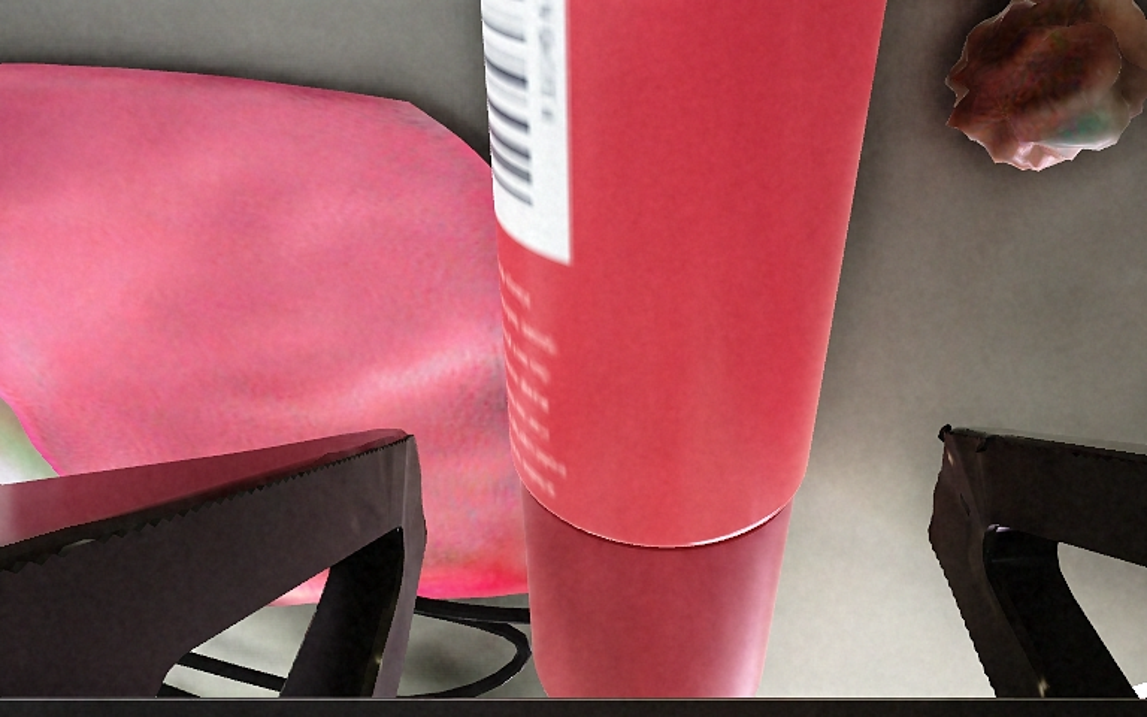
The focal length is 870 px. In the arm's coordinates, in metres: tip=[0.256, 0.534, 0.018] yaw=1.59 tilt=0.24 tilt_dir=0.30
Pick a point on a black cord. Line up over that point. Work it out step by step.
Black cord: pixel (499, 617)
Spot straight below the gripper: (646, 354)
Gap right in the picture ≈ -0.022 m
Gap up in the picture ≈ -0.043 m
Picture right, in the arm's axes = (cos(yaw), sin(yaw)) = (cos(1.59), sin(1.59)) = (-0.019, 1.000)
Picture up, in the arm's axes = (-sin(yaw), cos(yaw)) = (-1.000, -0.019)
Move = gap right · picture right + gap up · picture up = -0.022 · (-0.019, 1.000) + (-0.043) · (-1.000, -0.019) = (0.043, -0.021) m
Target = tip + move = (0.256, 0.534) + (0.043, -0.021) = (0.299, 0.513) m
Length of the move = √(0.043² + (-0.021)²) = 0.048 m
Lined up before moving (within 0.02 m)? 0.048 ≥ 0.02, so no
